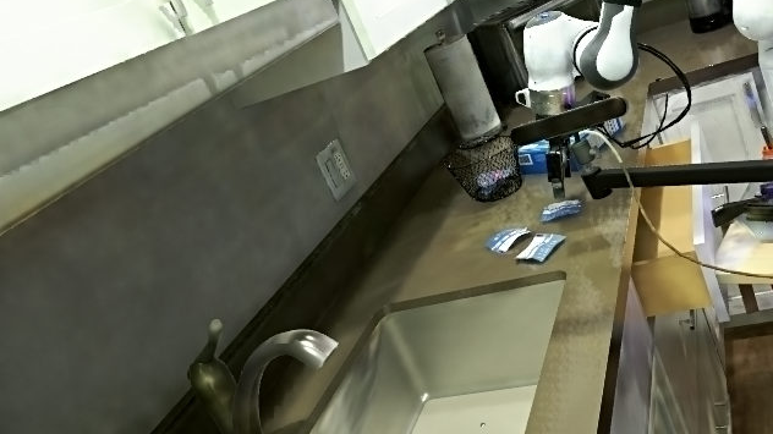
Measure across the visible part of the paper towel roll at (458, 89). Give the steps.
Physical size ≈ 12.9 cm
Opposite edges: (442, 97), (484, 79)
Size in the image = sqrt((484 - 442)^2 + (97 - 79)^2) = 46 px
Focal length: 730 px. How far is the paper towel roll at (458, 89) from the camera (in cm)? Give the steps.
Depth = focal length * physical size / size in the image = 730 * 12.9 / 46 = 204.7 cm
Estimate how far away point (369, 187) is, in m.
1.782
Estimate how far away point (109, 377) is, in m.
1.021
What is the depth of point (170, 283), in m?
1.160
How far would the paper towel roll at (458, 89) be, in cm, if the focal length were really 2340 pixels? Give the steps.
Depth = focal length * physical size / size in the image = 2340 * 12.9 / 46 = 656.2 cm
